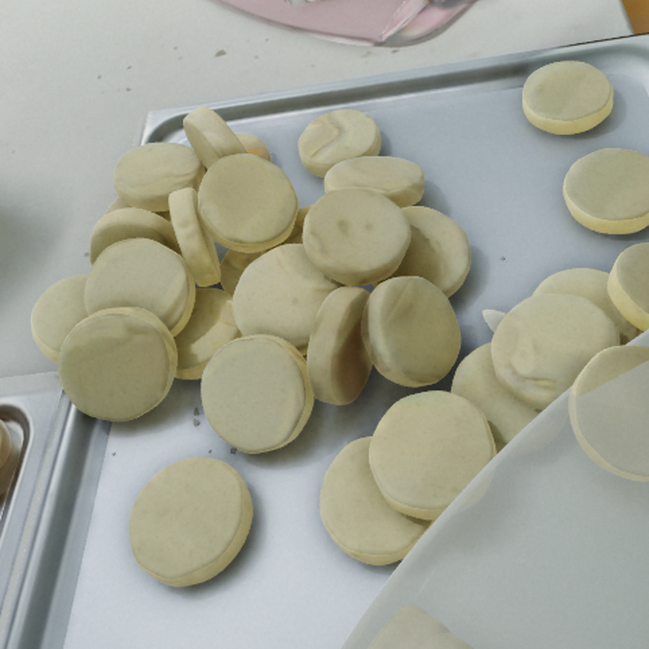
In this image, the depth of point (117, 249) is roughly 15.8 in.
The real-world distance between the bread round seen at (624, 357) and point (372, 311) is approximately 4.3 in.
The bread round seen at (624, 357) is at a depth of 12.2 in.
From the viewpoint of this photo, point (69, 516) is 14.8 in away.
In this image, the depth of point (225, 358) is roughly 14.3 in.
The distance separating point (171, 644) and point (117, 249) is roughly 7.2 in.
